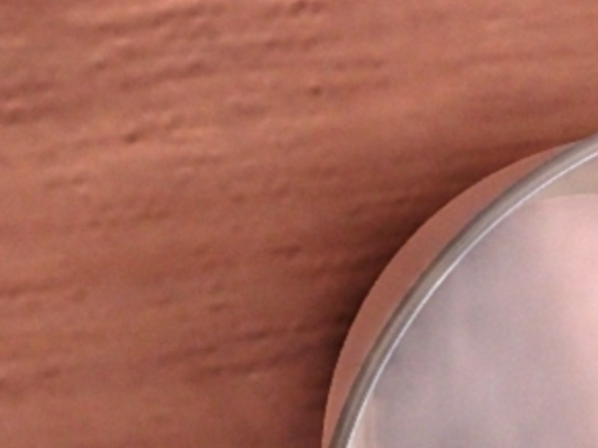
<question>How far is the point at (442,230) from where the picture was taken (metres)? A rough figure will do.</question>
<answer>0.12 m</answer>
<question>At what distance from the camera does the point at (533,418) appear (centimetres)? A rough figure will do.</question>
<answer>16 cm</answer>
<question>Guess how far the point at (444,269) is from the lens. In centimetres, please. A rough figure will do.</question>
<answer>10 cm</answer>
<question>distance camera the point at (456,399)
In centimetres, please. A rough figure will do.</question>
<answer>16 cm</answer>
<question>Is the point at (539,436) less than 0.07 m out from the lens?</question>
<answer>No</answer>
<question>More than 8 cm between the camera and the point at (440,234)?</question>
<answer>Yes</answer>
